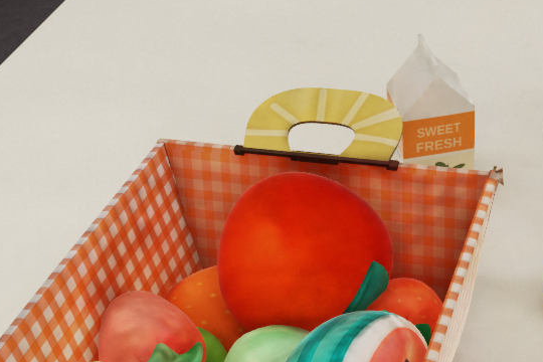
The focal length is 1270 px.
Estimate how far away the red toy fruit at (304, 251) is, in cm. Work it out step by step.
Physical span: about 8.0 cm
Opposite edges: (218, 251), (392, 251)
Apparent span = 392 - 218 = 174 px
Distance from the camera = focal length * physical span / apparent span = 1270 * 8.0 / 174 = 58.4 cm
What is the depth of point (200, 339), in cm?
57.0
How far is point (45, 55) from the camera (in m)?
0.958
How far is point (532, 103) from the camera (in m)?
0.822
